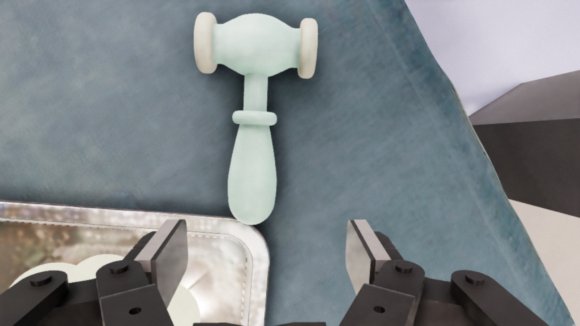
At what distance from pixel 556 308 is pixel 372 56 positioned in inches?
8.46

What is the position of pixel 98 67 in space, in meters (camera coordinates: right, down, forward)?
(-0.122, -0.061, 0.235)

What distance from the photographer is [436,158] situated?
245mm

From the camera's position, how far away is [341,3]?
23.7 cm

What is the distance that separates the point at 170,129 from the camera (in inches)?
9.40

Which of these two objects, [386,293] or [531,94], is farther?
[531,94]

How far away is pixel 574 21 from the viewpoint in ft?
2.063

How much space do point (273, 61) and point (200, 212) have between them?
108mm

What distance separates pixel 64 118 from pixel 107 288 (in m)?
0.182

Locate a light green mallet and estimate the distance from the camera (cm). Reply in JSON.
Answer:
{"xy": [257, 60], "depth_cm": 20.5}

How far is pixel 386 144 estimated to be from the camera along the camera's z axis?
24.4cm

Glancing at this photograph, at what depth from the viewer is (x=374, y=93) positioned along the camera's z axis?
0.791 feet

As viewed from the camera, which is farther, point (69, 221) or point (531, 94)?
point (531, 94)

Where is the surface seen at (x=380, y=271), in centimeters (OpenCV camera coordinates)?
(2.6, 3.1, 10.6)

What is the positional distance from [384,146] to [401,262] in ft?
0.471

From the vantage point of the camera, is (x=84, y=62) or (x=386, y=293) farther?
(x=84, y=62)

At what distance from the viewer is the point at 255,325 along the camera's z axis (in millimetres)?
236

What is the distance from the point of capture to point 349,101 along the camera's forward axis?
241mm
